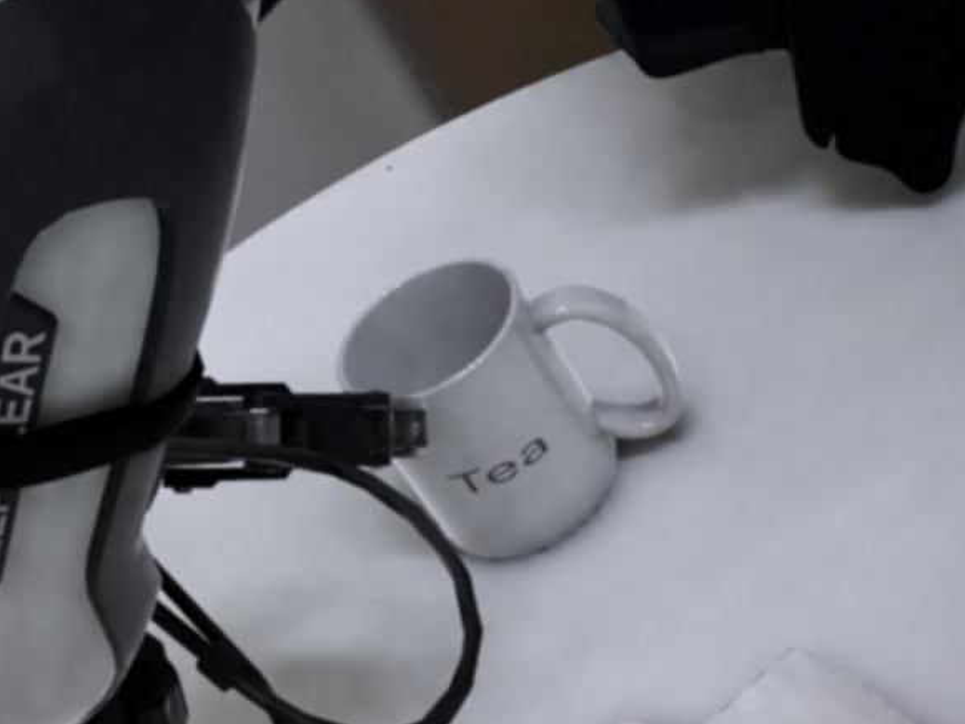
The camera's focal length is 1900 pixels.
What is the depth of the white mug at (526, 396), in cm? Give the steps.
Physical span ≈ 11.7 cm
Opposite edges: (431, 264), (600, 499)
Apparent span = √((600 - 431)² + (499 - 264)²) = 289 px
Depth = focal length · physical span / apparent span = 1900 · 11.7 / 289 = 76.9 cm
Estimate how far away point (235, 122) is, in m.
0.306
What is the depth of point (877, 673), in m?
0.646
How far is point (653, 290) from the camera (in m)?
0.857
